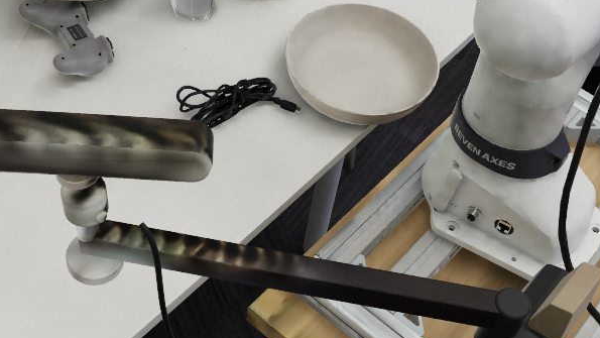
Q1. I'm wondering how far the surface at column 518, row 237 is from the grey game controller located at column 70, row 62. In cm, please.
A1. 62.5cm.

Q2. Give me the range from the camera to the large beige dish located at column 366, row 76. In cm, please.
A2. 130.9cm.

Q3. If you measured from the camera, would the grey game controller located at column 70, row 62 or the surface at column 518, row 237 be closer?
A3. The surface at column 518, row 237.

Q4. Checking: how far is the surface at column 277, row 267 from my camera right now (cm)?
A4. 67.2cm.

Q5. I'd like to know the distance between the surface at column 449, row 104 and the large beige dish located at column 366, row 76. In cm, please.
A5. 101.9cm.

